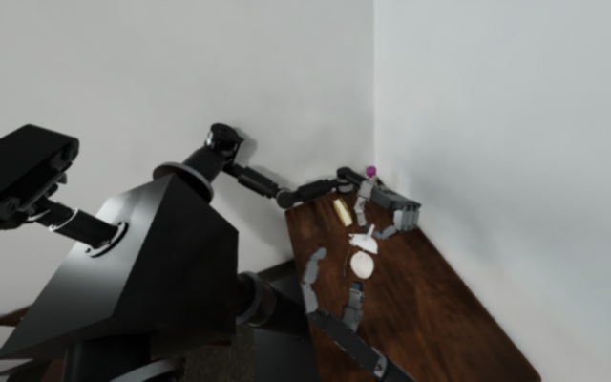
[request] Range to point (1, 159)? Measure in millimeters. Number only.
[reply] 205
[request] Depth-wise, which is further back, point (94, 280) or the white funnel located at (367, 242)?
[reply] white funnel located at (367, 242)
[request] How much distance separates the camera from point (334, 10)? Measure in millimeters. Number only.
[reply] 601
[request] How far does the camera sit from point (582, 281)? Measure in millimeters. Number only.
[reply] 352
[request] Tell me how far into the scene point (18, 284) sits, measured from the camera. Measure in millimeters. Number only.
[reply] 1066
